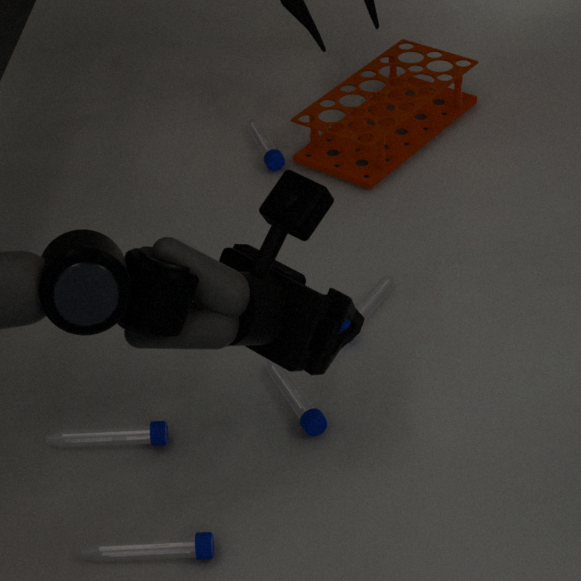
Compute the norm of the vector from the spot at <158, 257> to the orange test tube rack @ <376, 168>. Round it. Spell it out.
fifty-four centimetres
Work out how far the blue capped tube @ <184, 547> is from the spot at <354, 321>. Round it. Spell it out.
twenty-three centimetres
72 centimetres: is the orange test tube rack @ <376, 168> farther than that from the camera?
yes
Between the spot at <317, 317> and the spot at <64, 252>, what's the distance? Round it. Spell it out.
twenty-one centimetres
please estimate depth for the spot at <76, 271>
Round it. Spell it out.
one hundred two centimetres
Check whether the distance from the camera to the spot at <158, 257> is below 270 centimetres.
yes
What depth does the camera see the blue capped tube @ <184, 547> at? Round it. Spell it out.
one hundred fourteen centimetres
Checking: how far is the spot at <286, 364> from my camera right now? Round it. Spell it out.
one hundred fourteen centimetres
